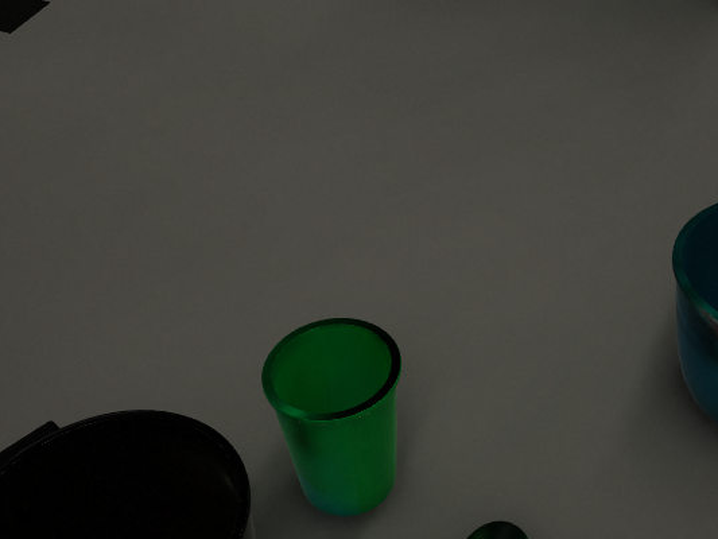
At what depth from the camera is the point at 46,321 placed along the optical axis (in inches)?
27.68

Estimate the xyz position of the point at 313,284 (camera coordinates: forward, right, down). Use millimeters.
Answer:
(707, -26, 9)

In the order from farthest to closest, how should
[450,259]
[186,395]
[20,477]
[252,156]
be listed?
[252,156]
[450,259]
[186,395]
[20,477]

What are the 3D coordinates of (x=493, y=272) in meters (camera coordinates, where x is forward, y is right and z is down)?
(0.702, 0.075, 0.002)

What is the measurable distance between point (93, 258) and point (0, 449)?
0.15 m

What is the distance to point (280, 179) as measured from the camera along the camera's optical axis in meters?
0.78

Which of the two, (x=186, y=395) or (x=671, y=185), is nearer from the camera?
(x=186, y=395)

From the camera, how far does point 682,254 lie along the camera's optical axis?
58.3 cm

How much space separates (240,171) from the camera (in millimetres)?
794

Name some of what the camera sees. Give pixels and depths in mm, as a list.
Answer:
- green cup (336, 468): 552 mm

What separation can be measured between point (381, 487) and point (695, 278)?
0.19m

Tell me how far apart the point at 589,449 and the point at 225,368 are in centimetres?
19.4

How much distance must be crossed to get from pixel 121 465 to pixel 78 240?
0.782 ft

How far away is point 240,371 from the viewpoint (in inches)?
26.01

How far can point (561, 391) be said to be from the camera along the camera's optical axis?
63.0 cm

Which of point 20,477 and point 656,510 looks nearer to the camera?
point 20,477

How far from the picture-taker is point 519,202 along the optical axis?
2.449 ft

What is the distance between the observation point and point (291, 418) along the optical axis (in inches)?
20.78
